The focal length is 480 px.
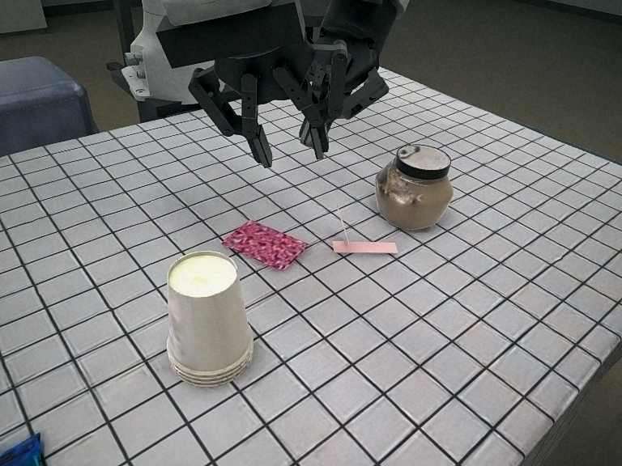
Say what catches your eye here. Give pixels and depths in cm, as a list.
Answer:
- pink patterned card (240, 240): 55.2 cm
- brown jar (393, 195): 56.5 cm
- pink paper strip (367, 247): 55.5 cm
- paper cup (217, 383): 39.9 cm

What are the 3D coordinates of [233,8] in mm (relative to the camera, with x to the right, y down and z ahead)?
(-45, -131, 281)

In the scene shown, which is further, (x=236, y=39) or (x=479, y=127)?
(x=479, y=127)

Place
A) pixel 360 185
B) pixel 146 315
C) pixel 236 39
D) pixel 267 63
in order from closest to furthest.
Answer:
pixel 236 39 → pixel 267 63 → pixel 146 315 → pixel 360 185

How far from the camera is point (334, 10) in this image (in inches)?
20.33

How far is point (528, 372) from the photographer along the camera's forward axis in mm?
430

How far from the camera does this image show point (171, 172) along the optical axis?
2.197ft

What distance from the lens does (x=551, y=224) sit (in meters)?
0.62

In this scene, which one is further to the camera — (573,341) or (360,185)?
(360,185)

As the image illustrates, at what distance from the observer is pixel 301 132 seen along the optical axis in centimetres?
55.0

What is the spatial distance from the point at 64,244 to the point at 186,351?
24.6 centimetres

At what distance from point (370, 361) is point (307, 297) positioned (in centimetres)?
9.6

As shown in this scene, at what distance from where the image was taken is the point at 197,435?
365 millimetres

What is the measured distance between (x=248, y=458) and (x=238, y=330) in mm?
94

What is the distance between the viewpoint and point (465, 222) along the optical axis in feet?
2.02

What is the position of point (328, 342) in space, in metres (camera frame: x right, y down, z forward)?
(0.016, 0.101, 0.444)

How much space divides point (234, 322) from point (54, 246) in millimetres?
275

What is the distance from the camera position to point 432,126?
84.6 cm
